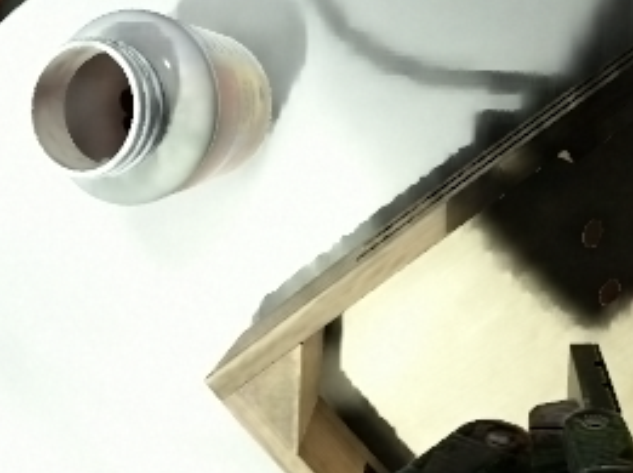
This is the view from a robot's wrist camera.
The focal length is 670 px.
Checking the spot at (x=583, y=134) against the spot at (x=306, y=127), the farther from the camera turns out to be the spot at (x=306, y=127).
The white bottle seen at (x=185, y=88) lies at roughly 7 inches from the camera.
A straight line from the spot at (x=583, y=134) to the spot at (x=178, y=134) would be 5 inches long.
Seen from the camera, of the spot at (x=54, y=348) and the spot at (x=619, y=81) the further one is the spot at (x=54, y=348).
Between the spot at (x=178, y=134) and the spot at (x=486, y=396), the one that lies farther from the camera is the spot at (x=486, y=396).
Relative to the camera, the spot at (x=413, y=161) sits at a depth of 10 inches.
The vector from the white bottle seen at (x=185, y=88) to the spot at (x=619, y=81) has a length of 5 inches.
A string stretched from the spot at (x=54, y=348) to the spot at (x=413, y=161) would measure 7 inches.
